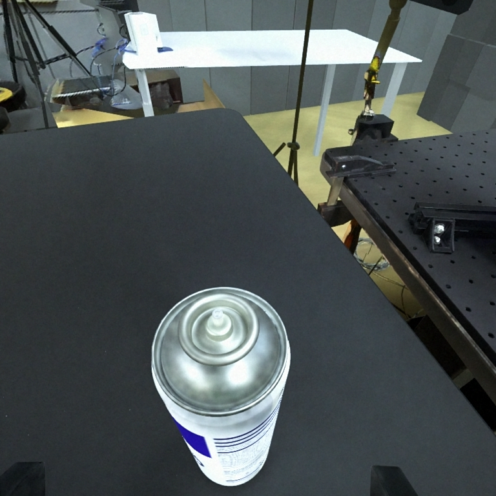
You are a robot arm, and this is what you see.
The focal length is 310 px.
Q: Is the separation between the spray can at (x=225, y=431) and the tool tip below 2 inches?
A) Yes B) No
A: A
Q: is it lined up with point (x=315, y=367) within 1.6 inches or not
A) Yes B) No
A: B
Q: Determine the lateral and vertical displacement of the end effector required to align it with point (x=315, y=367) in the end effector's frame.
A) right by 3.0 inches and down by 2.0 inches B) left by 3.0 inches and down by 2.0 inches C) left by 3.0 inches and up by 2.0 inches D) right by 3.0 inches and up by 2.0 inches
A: A
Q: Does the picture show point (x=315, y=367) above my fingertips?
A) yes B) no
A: A
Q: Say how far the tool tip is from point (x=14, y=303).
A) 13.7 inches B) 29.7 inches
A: A
